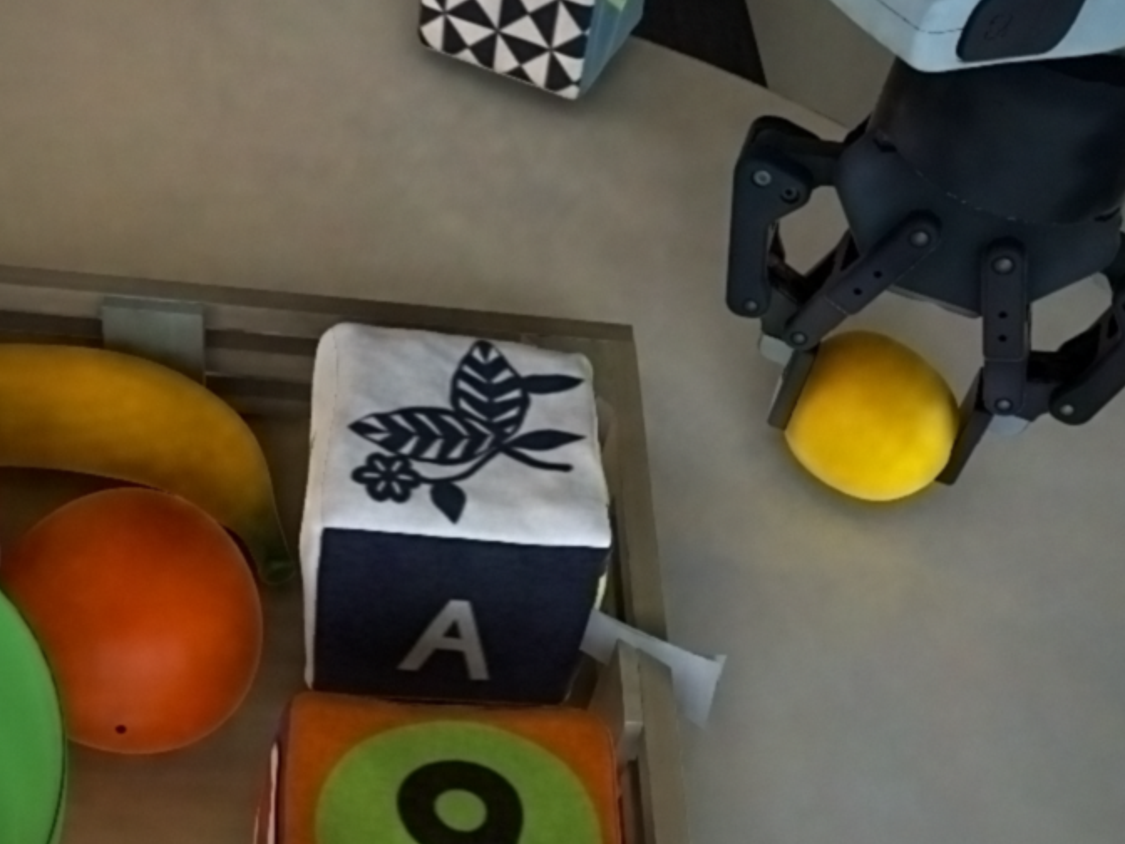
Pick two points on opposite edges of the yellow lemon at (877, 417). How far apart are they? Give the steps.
Real size ~ 5.4 cm
Endpoints: (847, 493), (907, 345)
Apparent size = sqrt((907 - 847)**2 + (493 - 345)**2) = 160 px
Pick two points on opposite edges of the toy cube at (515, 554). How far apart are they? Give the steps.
Real size ~ 10.3 cm
Endpoints: (501, 703), (536, 347)
Apparent size = sqrt((536 - 501)**2 + (703 - 347)**2) = 358 px
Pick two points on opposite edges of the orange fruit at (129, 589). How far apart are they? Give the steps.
Real size ~ 7.0 cm
Endpoints: (85, 496), (199, 739)
Apparent size = sqrt((199 - 85)**2 + (739 - 496)**2) = 268 px
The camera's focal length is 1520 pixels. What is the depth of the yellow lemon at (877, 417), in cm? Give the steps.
Distance from the camera = focal length * real size / apparent size = 1520 * 5.4 / 160 = 51.3 cm
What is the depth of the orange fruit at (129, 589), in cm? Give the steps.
Distance from the camera = focal length * real size / apparent size = 1520 * 7.0 / 268 = 39.7 cm
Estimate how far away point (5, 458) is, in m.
0.46
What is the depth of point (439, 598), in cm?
40.5
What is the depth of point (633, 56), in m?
0.69
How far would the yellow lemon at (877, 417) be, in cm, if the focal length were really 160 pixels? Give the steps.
Distance from the camera = focal length * real size / apparent size = 160 * 5.4 / 160 = 5.4 cm
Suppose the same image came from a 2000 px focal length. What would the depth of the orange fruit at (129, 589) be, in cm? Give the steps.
Distance from the camera = focal length * real size / apparent size = 2000 * 7.0 / 268 = 52.2 cm
